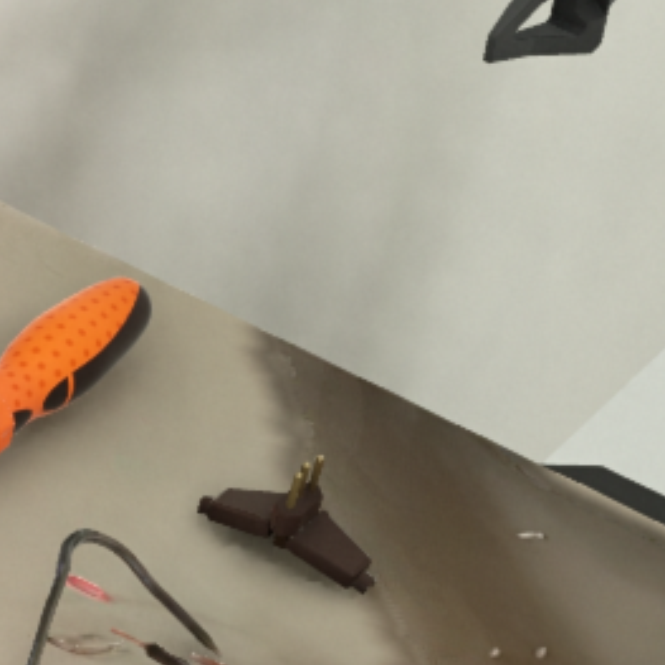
Question: Out of the point at (646, 481) and the dark brown connector @ (314, 524), which is closer in?
(1) the point at (646, 481)
(2) the dark brown connector @ (314, 524)
Answer: 2

Question: If I'm looking through this camera, how far away is the orange handled screwdriver @ (18, 378)?
(1) 11.6ft
(2) 19.5ft
(3) 4.1ft
(4) 6.9ft
Answer: 3

Question: Any idea how far the red wire @ (173, 663) is from the point at (264, 476)? Measure in feet.
Answer: 0.5ft

Question: Camera-to-red wire @ (173, 663) range?
(1) 3.7ft
(2) 6.2ft
(3) 2.3ft
Answer: 1

Question: Tell me the distance from the viewpoint to the point at (479, 600).
(1) 1.3ft
(2) 4.1ft
(3) 2.3ft
(4) 0.7ft
Answer: 2

